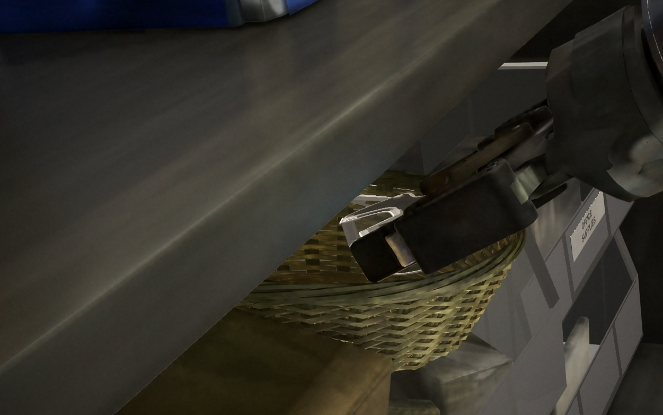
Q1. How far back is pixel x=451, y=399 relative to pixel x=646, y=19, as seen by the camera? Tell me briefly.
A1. Something like 15.5 cm.

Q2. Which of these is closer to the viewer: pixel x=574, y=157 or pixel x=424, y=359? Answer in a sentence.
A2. Pixel x=574, y=157 is closer.

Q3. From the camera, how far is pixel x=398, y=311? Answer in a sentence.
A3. The camera is 55.2 cm from pixel x=398, y=311.

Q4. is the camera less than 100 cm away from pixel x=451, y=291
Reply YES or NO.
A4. YES

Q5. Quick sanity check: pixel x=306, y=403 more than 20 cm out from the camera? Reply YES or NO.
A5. YES

